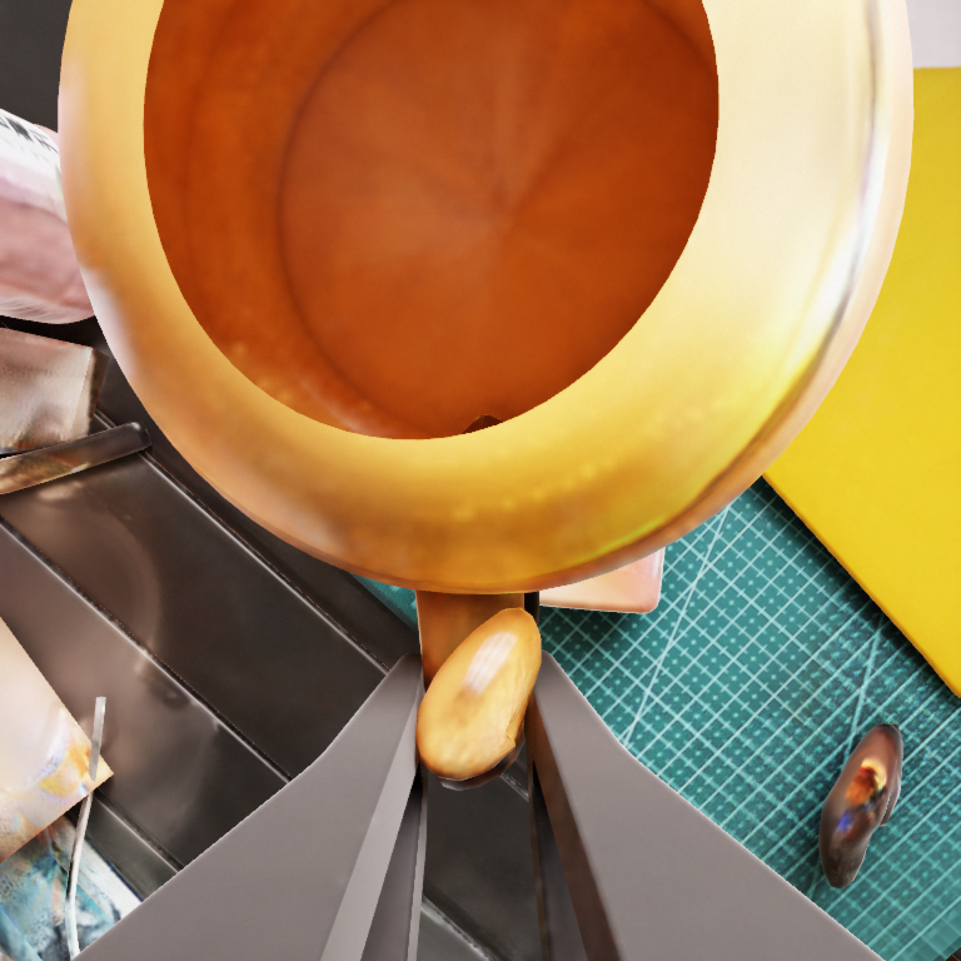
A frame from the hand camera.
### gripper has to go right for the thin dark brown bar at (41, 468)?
No

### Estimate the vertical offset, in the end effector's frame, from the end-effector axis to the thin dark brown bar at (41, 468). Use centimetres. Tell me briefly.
Go 5.5 cm down.

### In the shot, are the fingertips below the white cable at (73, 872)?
No.

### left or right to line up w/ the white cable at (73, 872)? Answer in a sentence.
The side of the gripper that the white cable at (73, 872) is on is the left.

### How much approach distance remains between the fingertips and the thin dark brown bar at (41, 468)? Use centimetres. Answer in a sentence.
The forward distance from the fingertips along the tool axis to the thin dark brown bar at (41, 468) is 17.9 cm.

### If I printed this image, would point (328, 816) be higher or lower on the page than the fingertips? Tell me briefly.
In the image, point (328, 816) appears lower than the fingertips.

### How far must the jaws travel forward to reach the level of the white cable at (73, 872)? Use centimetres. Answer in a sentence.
Moving straight along its axis, the tool tip reaches the level of the white cable at (73, 872) after 10.5 cm.

